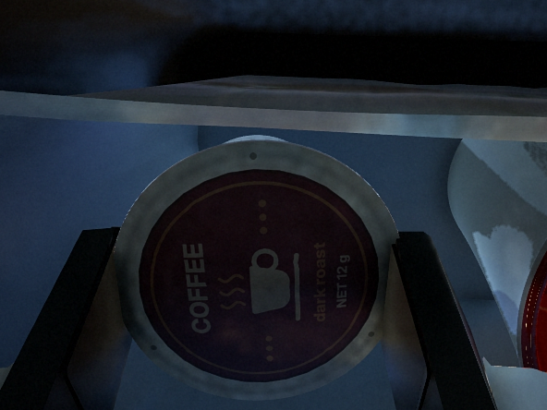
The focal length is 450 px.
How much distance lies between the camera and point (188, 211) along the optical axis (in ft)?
0.24

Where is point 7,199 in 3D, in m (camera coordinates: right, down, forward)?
(-0.052, -0.001, 0.090)

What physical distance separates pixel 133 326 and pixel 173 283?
1.2cm

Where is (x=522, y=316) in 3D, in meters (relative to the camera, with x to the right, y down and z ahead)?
(0.051, 0.023, 0.093)

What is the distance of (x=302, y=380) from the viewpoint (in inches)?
3.40

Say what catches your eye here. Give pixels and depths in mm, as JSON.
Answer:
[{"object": "coffee pod", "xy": [208, 271], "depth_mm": 77}]

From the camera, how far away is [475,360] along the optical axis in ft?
0.19

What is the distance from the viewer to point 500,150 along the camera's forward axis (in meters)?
0.14

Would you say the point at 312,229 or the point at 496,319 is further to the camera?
the point at 496,319

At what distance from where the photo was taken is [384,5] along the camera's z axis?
65 millimetres

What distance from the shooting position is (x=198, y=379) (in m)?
0.09

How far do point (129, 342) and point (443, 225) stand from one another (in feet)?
0.51

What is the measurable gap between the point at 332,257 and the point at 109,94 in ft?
0.15

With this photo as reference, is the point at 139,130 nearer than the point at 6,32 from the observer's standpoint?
No

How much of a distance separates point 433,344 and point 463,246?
0.15 metres

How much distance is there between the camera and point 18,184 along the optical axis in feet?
0.30

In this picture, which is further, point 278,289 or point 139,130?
point 139,130

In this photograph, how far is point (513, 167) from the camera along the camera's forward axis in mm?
125
